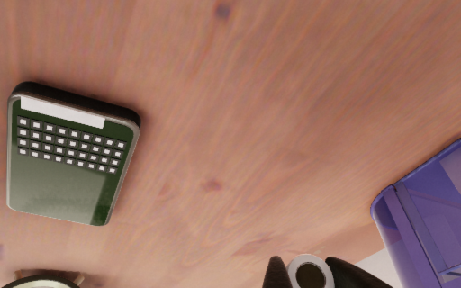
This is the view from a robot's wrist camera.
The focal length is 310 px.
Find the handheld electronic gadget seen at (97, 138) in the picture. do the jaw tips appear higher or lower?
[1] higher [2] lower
2
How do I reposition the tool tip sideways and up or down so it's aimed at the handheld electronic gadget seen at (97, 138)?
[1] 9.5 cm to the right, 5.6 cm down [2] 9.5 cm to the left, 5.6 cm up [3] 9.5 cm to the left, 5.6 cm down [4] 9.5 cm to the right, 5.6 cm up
2
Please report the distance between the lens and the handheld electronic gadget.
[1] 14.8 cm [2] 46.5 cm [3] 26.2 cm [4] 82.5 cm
1
